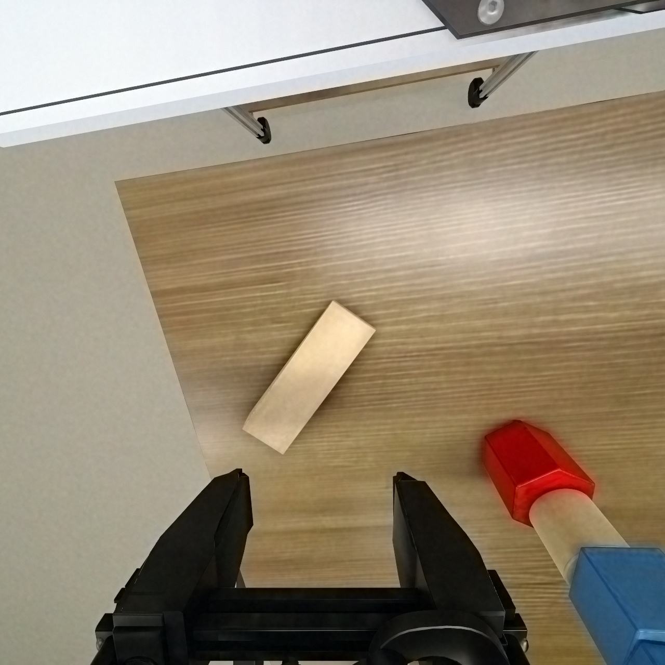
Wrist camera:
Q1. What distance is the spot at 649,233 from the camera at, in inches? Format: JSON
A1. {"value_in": 6.1}

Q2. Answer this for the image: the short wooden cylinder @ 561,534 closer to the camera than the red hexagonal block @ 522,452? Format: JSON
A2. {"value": true}

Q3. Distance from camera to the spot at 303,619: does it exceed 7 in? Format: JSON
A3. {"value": false}

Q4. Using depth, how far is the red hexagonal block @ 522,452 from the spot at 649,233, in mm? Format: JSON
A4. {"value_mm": 123}

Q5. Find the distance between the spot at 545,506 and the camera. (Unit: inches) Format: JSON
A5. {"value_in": 6.1}

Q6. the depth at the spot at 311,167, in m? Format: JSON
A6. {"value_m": 0.156}

